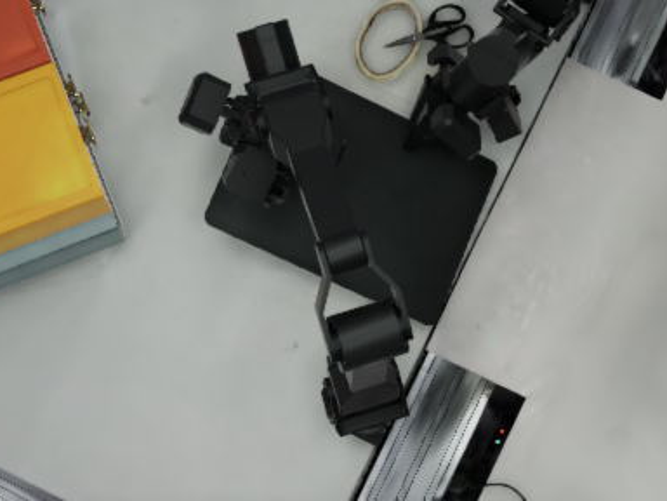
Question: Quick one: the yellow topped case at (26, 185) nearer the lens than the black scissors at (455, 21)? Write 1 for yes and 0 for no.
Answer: 1

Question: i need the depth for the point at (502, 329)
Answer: 6.8ft

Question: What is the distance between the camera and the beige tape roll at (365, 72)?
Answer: 6.9ft

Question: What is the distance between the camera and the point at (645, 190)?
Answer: 6.9ft

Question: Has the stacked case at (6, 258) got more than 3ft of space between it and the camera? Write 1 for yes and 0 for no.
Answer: 1

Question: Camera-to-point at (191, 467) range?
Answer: 6.7ft

